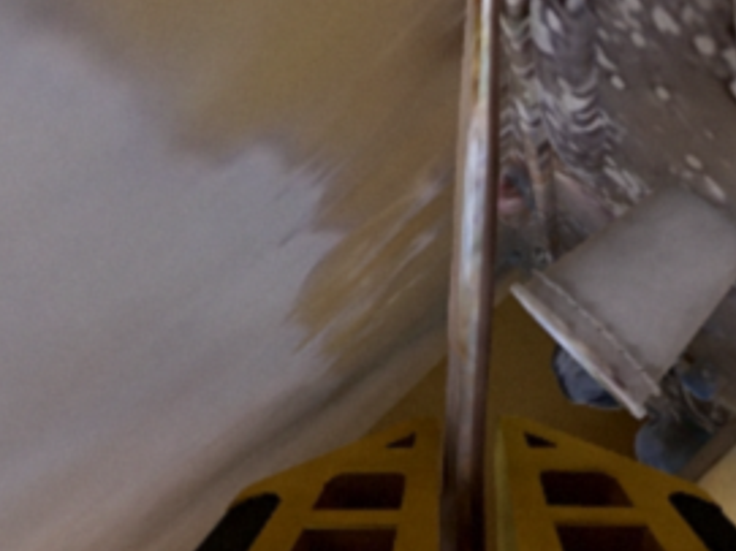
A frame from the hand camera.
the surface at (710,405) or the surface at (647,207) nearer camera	surface at (647,207)
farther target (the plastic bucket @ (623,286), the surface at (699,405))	surface at (699,405)
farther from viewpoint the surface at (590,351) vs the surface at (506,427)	surface at (590,351)
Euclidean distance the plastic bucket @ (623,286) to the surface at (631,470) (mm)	412
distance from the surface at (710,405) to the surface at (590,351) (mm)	1031
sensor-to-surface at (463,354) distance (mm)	64
